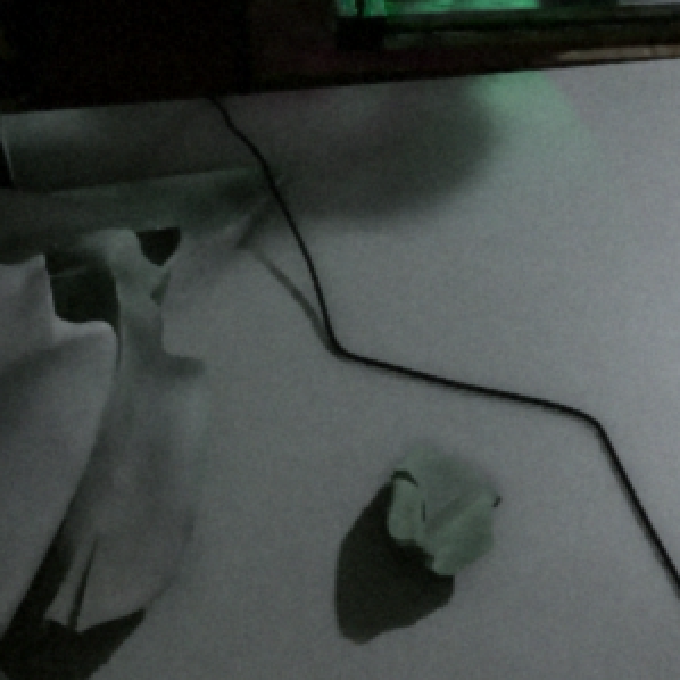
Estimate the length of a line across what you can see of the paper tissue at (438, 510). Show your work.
True size ≈ 6.9 cm
Edge pixels: (389, 477), (493, 547)
Apparent size = √((493 - 389)² + (547 - 477)²) = 125 px
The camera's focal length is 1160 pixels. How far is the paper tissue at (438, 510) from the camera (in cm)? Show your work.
Depth = focal length · true size / apparent size = 1160 · 6.9 / 125 = 64.0 cm
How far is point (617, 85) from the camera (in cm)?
90.5
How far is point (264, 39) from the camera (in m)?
0.903
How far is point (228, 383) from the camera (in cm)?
72.2
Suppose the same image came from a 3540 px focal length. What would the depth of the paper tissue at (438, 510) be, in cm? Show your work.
Depth = focal length · true size / apparent size = 3540 · 6.9 / 125 = 195.4 cm
